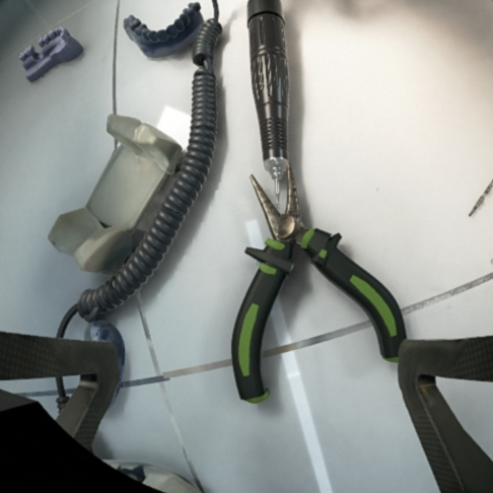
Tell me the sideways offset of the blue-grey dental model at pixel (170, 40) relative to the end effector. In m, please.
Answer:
0.06 m to the left
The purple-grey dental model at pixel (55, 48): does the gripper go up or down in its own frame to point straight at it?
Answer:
up
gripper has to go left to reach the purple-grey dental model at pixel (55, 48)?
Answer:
yes
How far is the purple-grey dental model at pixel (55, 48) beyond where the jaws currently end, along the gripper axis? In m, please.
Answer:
around 0.11 m
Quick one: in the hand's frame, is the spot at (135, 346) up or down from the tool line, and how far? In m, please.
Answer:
0.02 m down
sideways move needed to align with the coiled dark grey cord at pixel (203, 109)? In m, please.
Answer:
0.03 m to the left
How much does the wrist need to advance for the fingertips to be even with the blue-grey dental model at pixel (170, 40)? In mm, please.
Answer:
around 93 mm
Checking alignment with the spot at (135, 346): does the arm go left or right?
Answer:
left
